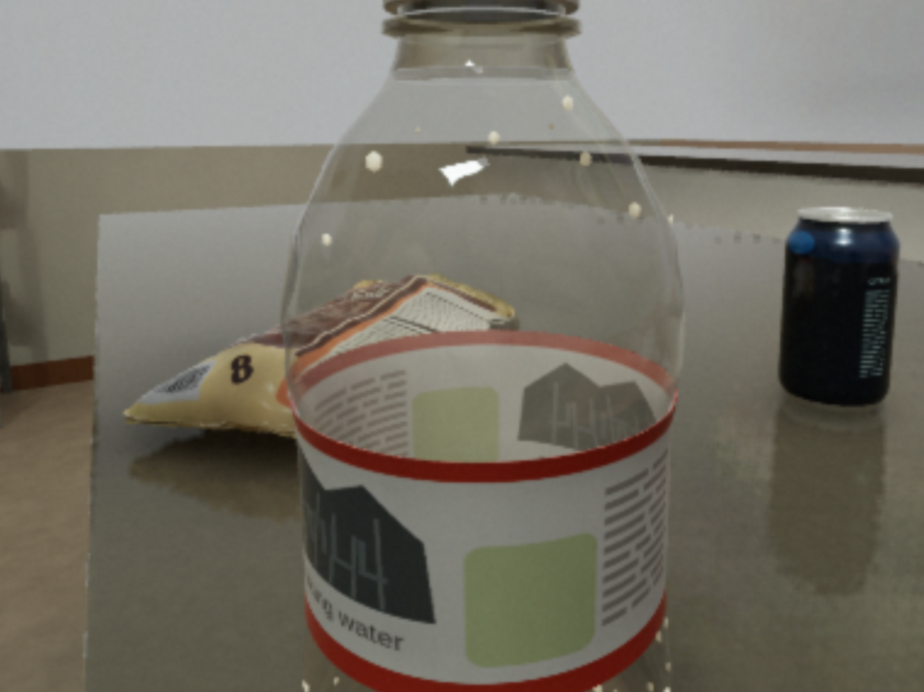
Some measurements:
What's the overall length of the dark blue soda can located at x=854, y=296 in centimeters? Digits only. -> 12.5
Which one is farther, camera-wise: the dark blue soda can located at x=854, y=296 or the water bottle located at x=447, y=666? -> dark blue soda can
